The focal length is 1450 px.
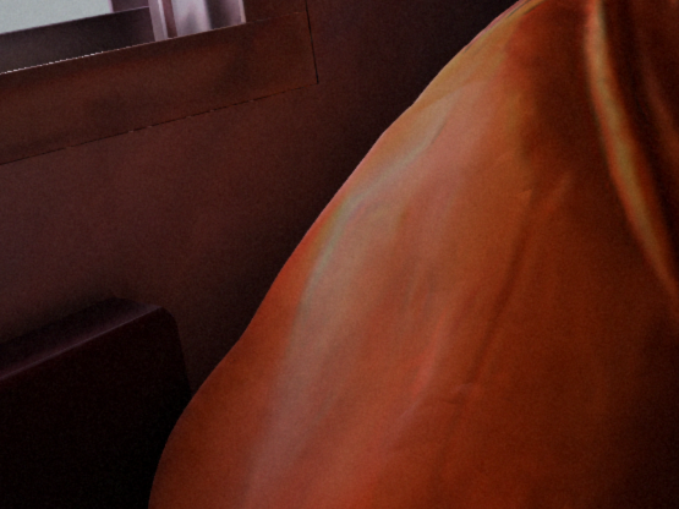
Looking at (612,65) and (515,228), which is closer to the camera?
(515,228)

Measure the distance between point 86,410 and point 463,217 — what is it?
0.152 m

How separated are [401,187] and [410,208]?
0.014 meters

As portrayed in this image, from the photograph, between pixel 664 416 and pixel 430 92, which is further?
pixel 430 92

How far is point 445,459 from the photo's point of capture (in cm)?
41.9

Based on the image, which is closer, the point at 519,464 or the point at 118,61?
the point at 519,464

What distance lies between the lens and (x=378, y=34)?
65.9 cm

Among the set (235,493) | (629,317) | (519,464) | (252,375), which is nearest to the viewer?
(519,464)

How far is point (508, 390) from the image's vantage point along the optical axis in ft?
1.409

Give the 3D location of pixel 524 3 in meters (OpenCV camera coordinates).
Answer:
(0.071, -0.097, 0.555)

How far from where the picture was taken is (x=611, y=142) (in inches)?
19.12

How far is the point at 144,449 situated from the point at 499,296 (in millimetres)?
158

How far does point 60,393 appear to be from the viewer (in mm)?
505

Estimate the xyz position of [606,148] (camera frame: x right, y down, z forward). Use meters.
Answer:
(0.089, -0.035, 0.484)

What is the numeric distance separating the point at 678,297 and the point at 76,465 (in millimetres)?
216

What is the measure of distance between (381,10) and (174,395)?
8.59 inches

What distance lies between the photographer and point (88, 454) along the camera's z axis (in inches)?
20.32

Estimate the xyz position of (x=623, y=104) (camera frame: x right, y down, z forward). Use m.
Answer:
(0.098, -0.052, 0.498)

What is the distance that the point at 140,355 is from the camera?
0.528 m

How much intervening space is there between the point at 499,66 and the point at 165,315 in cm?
15.3

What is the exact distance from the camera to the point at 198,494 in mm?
495

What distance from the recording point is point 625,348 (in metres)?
0.444

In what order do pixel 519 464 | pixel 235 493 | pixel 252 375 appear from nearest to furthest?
pixel 519 464
pixel 235 493
pixel 252 375
